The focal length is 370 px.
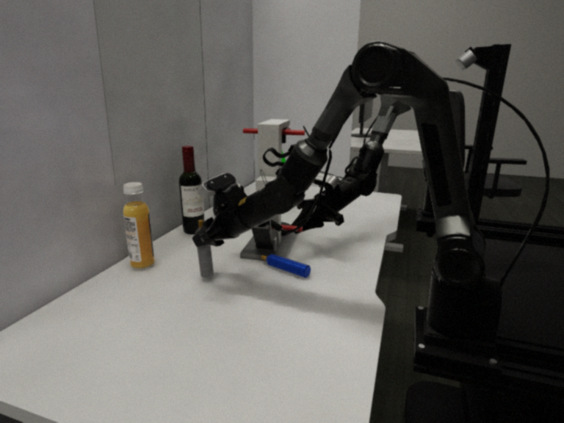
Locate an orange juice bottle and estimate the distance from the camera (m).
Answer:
(139, 236), 0.807 m

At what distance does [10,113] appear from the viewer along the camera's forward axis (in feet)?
1.956

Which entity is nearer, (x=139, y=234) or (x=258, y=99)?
(x=139, y=234)

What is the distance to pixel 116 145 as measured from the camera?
82.0 cm

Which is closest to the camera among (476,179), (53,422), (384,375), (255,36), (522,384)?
(53,422)

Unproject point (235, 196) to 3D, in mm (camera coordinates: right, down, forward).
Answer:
(-86, -28, 689)

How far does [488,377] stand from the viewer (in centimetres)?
53.3

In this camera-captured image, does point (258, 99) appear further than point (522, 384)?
Yes

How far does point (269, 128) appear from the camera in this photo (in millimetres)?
838

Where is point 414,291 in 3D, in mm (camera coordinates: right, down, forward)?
(778, 472, 2186)

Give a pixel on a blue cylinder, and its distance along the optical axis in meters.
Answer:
(299, 269), 0.796 meters

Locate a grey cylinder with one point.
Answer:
[205, 263]

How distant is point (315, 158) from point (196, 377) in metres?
0.364

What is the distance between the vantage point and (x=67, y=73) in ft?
2.237

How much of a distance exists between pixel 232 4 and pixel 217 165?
1.778ft

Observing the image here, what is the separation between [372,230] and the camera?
107.3 centimetres

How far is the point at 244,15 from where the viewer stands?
135.0 centimetres

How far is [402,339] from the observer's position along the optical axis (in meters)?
1.774

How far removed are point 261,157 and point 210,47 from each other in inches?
19.70

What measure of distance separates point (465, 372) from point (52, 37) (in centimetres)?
86.2
